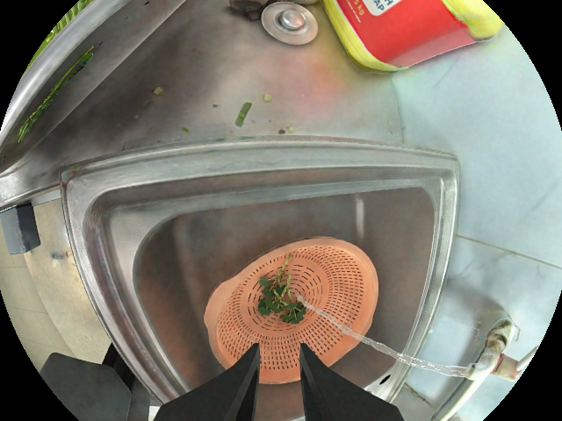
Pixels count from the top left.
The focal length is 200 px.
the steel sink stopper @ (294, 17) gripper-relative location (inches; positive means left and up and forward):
-1, 14, 5
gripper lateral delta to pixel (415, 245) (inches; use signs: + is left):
-8
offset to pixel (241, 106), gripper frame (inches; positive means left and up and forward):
2, 8, 5
